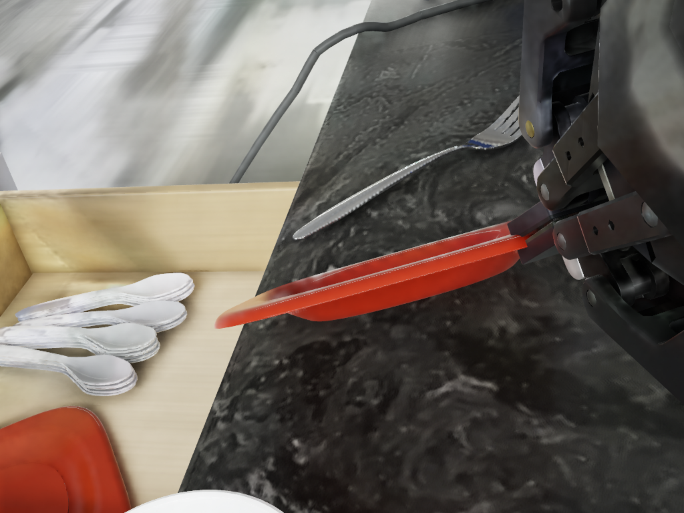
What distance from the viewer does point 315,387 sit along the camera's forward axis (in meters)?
0.36

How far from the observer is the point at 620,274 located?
22.5 centimetres

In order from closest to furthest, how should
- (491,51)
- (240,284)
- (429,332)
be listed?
(429,332)
(491,51)
(240,284)

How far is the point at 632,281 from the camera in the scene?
8.92 inches

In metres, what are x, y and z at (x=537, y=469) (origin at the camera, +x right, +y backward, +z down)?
(0.075, -0.310, 0.081)

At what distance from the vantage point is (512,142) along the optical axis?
507mm

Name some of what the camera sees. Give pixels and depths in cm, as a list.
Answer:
- red plate [496, 241]: 27.4 cm
- silver fork [484, 140]: 51.5 cm
- power cord [254, 150]: 71.8 cm

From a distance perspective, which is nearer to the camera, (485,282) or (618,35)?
(618,35)

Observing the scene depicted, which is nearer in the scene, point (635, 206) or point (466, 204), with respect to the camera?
point (635, 206)

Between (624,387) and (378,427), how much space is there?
0.340ft

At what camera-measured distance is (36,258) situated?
739 mm

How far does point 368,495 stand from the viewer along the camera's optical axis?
31.1 cm

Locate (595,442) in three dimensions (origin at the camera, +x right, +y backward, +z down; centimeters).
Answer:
(9.9, -31.7, 7.2)

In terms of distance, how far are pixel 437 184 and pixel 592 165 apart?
0.28 metres

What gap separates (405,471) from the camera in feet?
1.04

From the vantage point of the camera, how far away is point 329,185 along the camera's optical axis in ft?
1.65

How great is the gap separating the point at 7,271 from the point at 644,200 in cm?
66.3

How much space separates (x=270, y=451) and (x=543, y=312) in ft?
0.47
